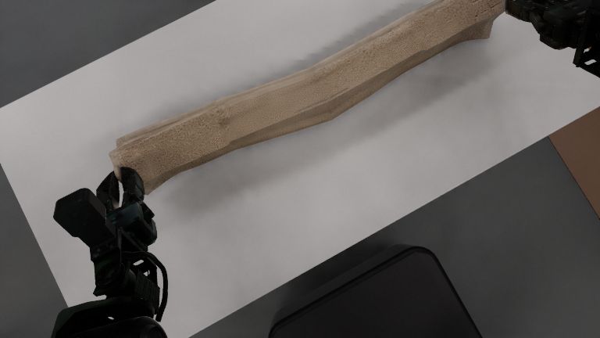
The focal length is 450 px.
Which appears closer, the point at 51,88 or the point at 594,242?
the point at 51,88

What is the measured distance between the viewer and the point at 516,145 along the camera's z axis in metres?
0.94

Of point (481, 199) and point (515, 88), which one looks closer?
point (515, 88)

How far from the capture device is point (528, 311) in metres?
1.65

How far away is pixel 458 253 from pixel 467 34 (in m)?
0.98

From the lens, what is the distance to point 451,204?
169.9 centimetres

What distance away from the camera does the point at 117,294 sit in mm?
565

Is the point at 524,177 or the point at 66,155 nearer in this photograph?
the point at 66,155

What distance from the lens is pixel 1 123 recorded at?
92.3 centimetres

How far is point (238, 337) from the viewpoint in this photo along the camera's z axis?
1.63 metres

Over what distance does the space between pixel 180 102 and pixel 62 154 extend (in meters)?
0.26

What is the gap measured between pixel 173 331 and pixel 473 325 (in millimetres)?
903

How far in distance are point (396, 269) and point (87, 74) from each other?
3.217 ft

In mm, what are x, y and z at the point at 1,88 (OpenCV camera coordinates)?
(-1167, -316, 1755)

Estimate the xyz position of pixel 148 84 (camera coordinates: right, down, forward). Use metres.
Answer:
(-0.318, -0.177, 0.939)

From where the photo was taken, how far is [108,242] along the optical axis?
59.4cm

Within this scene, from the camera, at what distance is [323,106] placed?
845 mm
